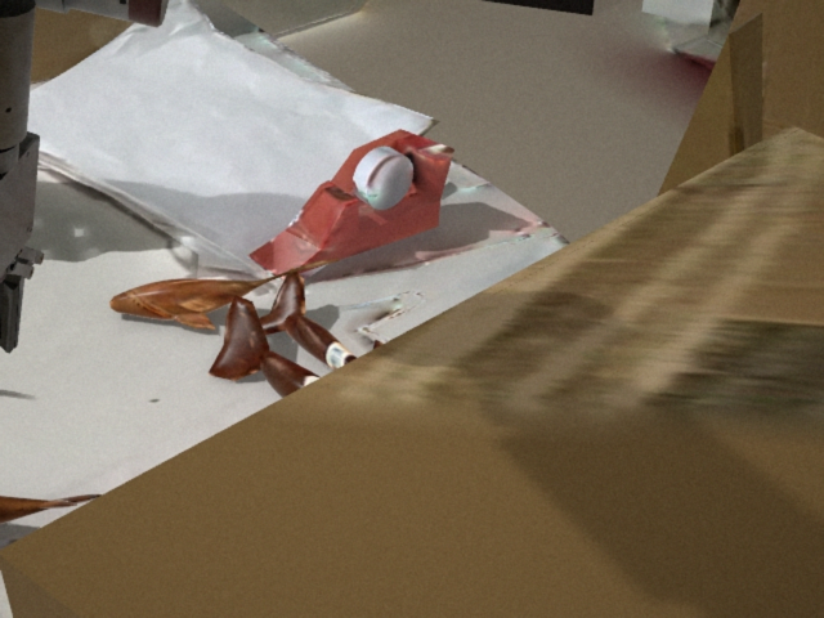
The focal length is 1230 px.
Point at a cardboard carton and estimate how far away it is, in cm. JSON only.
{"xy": [362, 371], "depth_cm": 73.8}
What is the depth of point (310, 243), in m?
1.27
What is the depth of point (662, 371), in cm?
73.0
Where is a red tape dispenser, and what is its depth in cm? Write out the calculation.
Position in the image: (376, 177)
Opposite edges: (339, 170), (367, 250)
Apparent size = √((367 - 339)² + (250 - 170)²) = 85 px
Physical size ≈ 9.2 cm
Depth = focal length · physical size / apparent size = 1230 · 9.2 / 85 = 133.1 cm
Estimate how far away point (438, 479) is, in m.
0.66
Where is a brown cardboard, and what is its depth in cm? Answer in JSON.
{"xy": [258, 532], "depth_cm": 62.5}
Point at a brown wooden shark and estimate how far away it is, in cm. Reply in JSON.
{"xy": [8, 507], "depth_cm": 95.9}
